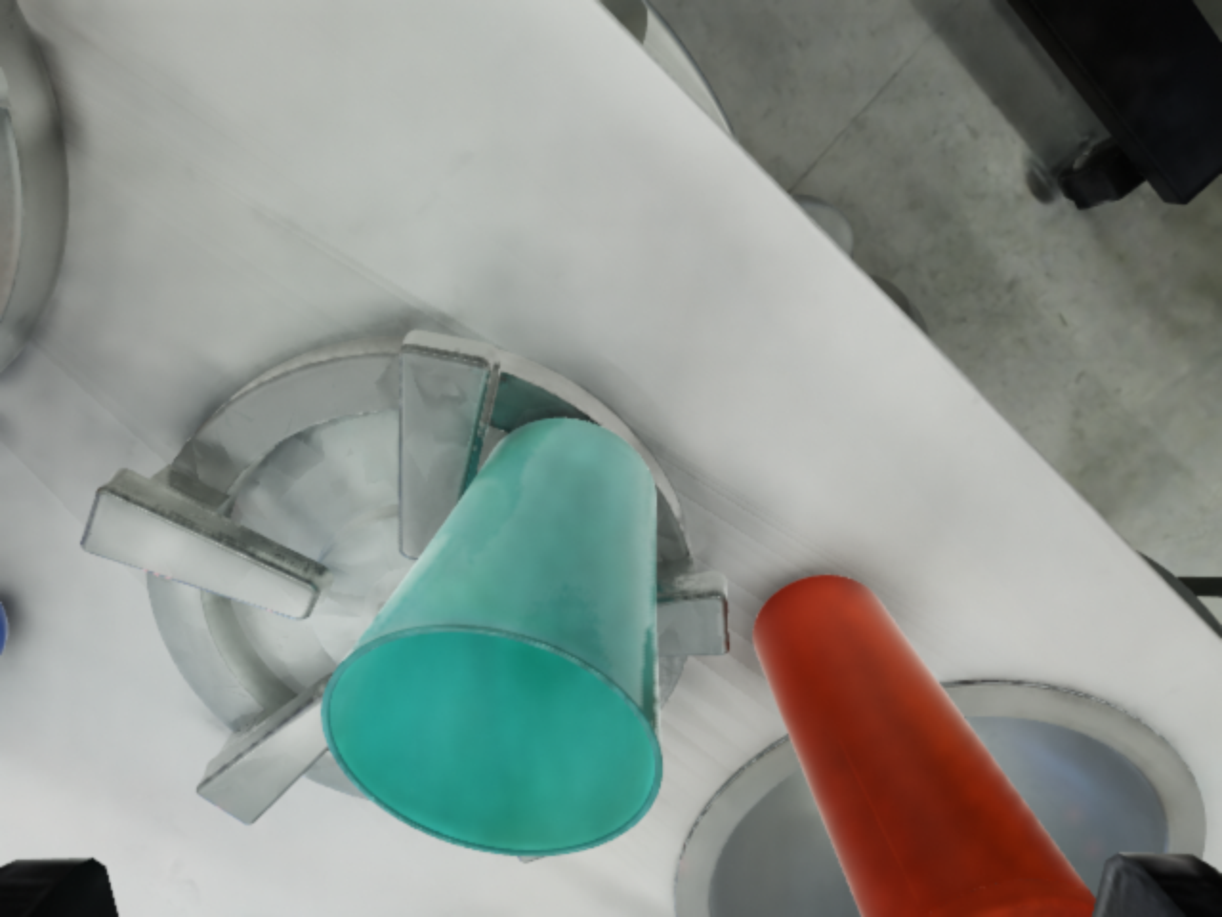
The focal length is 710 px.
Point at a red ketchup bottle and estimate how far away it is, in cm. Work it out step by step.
Location: (860, 746)
Edges: (823, 822), (966, 719)
Size in the image = √((966 - 823)² + (822 - 719)²) = 176 px
Physical size ≈ 3.4 cm
Depth = focal length × physical size / size in the image = 710 × 3.4 / 176 = 13.7 cm
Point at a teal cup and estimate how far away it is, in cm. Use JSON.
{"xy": [497, 625], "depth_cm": 8.8}
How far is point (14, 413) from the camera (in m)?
0.161
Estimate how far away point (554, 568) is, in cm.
10.1
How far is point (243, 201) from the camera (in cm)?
14.4
